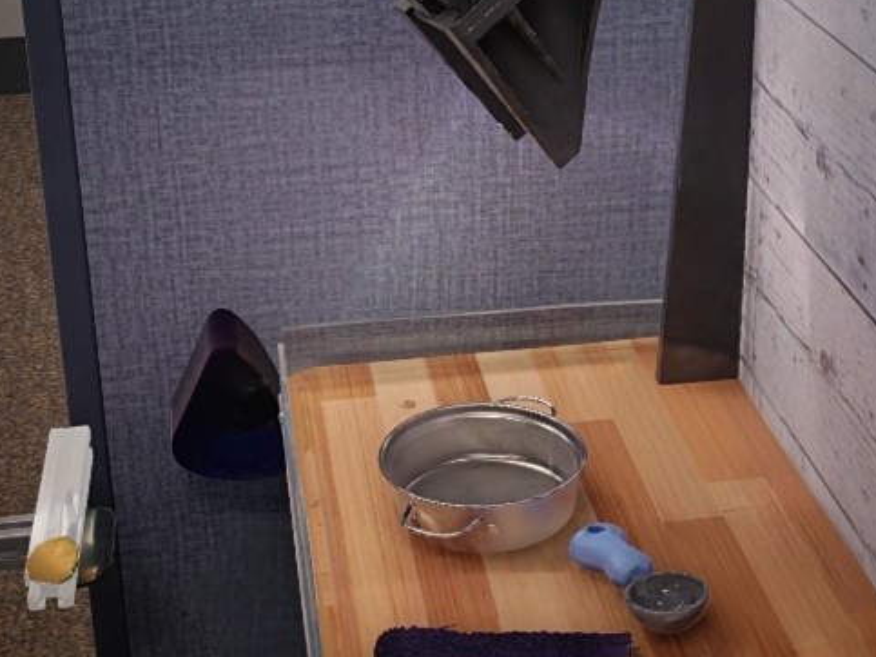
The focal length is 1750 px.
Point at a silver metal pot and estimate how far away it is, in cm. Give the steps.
Pixel: (528, 483)
Edge pixels: (390, 489), (585, 462)
Span in the image = √((585 - 390)² + (489 - 462)²) = 197 px
True span ≈ 9.1 cm
Distance = focal length · true span / span in the image = 1750 · 9.1 / 197 = 80.8 cm
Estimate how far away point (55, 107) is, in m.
0.906
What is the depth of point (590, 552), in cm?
76.1
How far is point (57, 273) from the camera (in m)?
0.934
